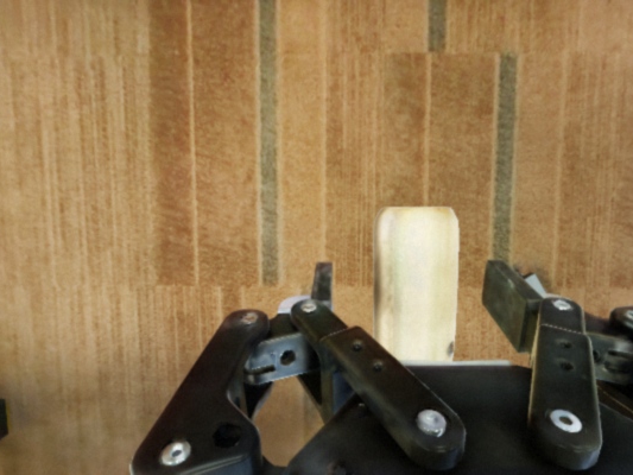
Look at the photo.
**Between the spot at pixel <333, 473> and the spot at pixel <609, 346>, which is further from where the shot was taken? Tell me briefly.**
The spot at pixel <609, 346>, I'd say.

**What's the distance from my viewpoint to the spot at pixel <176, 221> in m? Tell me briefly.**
Roughly 0.996 m.

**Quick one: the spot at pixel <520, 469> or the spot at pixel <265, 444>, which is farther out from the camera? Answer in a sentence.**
The spot at pixel <265, 444>, it's more distant.

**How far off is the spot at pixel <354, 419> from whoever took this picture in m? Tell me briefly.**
0.080 m, roughly.

